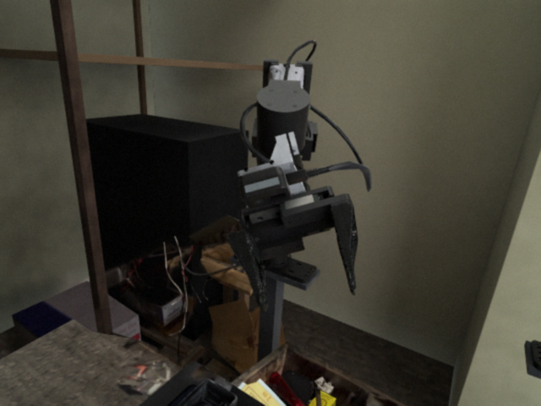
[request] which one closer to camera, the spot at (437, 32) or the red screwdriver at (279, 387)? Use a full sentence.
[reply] Weighing the spot at (437, 32) against the red screwdriver at (279, 387) for camera distance, the nearer is the red screwdriver at (279, 387).
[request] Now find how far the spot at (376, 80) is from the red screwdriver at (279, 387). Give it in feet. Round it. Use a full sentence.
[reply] Between the red screwdriver at (279, 387) and the spot at (376, 80), the distance is 5 ft.
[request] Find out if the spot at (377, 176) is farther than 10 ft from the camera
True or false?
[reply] False
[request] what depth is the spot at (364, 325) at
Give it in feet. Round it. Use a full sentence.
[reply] The camera is separated from the spot at (364, 325) by 7 ft.
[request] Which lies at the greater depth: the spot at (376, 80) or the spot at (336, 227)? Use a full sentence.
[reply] Given the spot at (376, 80) and the spot at (336, 227), the farther one from the lens is the spot at (376, 80).
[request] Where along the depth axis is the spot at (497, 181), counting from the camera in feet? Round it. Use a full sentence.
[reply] The spot at (497, 181) lies at roughly 5 ft from the camera.
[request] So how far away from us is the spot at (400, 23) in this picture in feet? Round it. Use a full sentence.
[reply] The range from the camera to the spot at (400, 23) is 5 ft.
